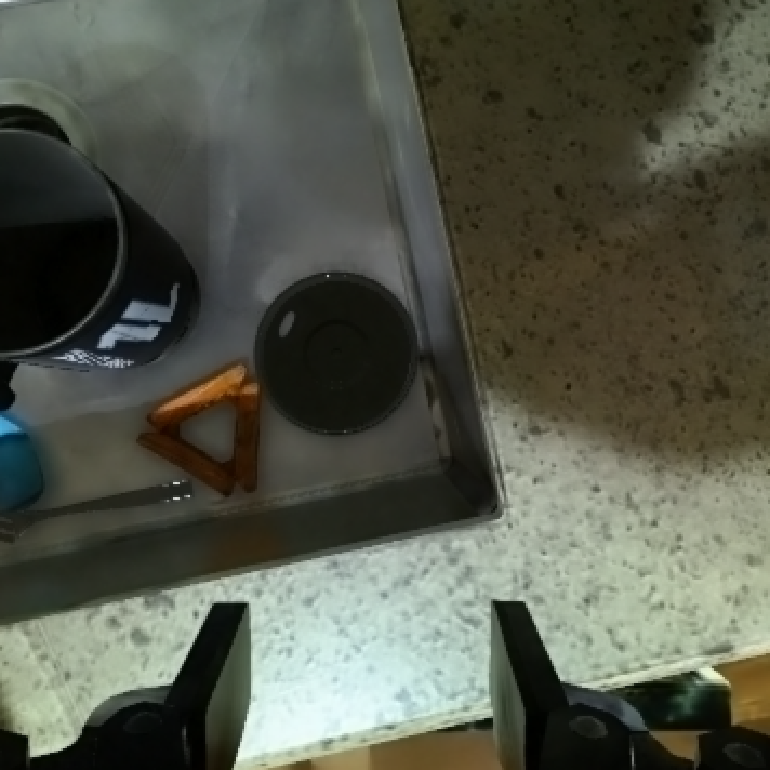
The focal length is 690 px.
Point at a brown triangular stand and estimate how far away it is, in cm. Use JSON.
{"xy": [239, 392], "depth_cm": 46.5}
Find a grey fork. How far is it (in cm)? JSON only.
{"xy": [128, 498], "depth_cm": 45.9}
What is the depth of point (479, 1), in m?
0.34
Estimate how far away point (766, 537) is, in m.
0.33
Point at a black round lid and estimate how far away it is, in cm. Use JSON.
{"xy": [375, 349], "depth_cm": 47.9}
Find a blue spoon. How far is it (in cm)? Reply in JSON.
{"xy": [11, 474], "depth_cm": 46.2}
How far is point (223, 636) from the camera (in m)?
0.12
